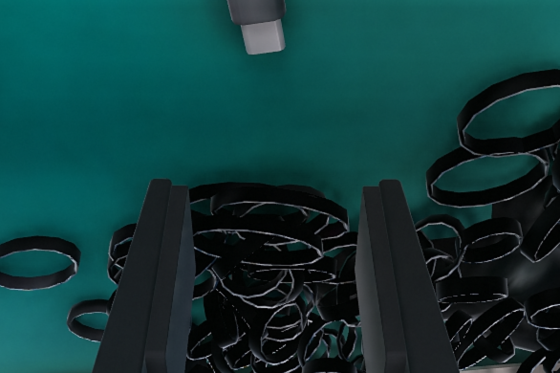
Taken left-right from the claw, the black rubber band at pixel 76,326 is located 6.4 centimetres left.
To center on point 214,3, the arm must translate left.
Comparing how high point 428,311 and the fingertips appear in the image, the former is lower.
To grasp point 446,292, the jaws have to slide right.
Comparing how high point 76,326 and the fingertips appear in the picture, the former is lower.
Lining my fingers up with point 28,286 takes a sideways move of 7.2 centimetres left.
